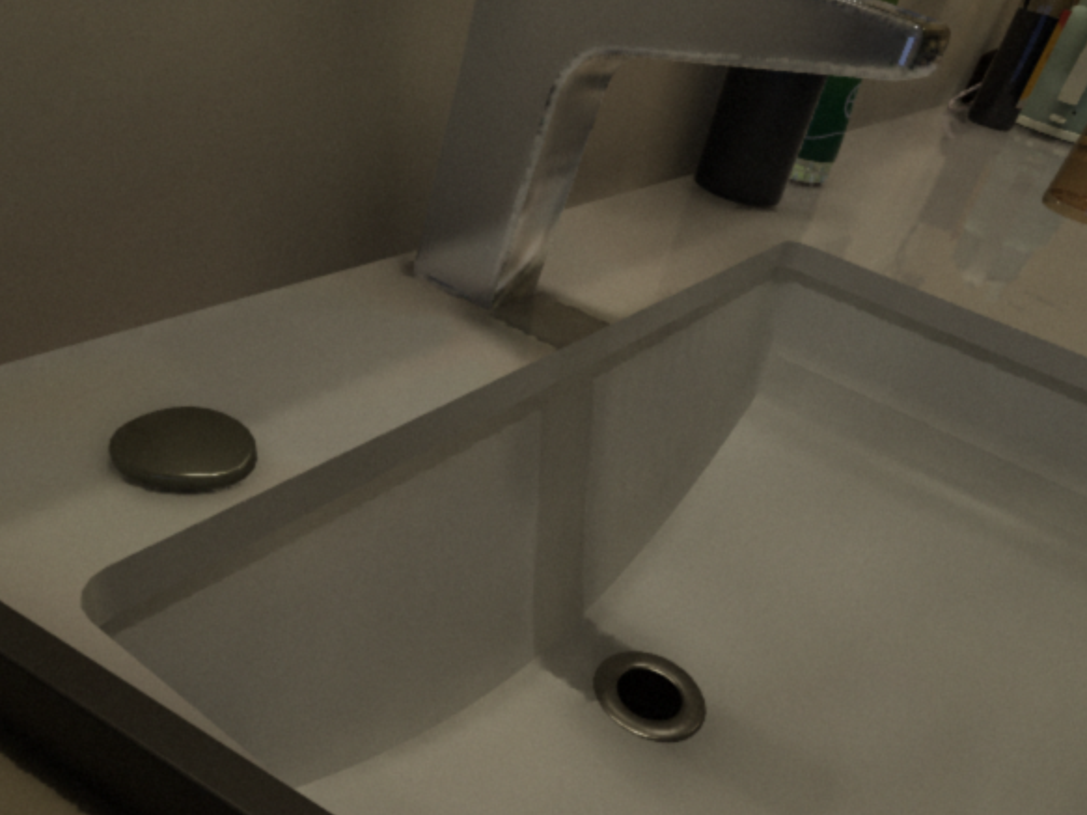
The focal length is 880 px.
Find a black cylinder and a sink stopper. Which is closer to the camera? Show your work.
Black cylinder: pixel (739, 144), depth ~ 60.3 cm
Sink stopper: pixel (213, 435), depth ~ 26.4 cm
Comparison: 26.4 < 60.3
Closer to the camera: sink stopper
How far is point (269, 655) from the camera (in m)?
0.291
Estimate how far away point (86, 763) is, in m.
0.163
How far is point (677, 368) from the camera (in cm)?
51.4
